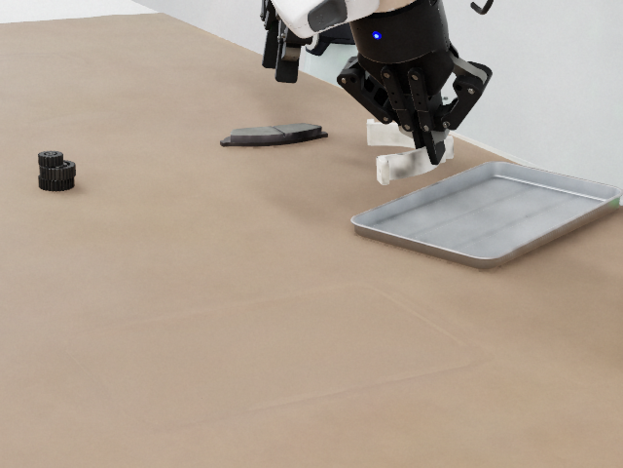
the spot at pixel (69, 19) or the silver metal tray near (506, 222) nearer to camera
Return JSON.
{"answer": "silver metal tray near (506, 222)"}

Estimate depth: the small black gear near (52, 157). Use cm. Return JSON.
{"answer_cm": 123.7}

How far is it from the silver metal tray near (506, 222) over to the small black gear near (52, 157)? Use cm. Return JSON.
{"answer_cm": 40.8}

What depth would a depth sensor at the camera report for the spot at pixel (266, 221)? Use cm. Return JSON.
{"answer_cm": 117.9}

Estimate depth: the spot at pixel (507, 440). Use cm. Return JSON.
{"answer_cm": 80.8}

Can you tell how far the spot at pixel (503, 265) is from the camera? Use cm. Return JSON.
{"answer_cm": 109.1}

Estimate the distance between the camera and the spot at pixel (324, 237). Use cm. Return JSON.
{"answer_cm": 114.4}

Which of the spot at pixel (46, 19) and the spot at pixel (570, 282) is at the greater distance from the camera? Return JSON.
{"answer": "spot at pixel (46, 19)"}

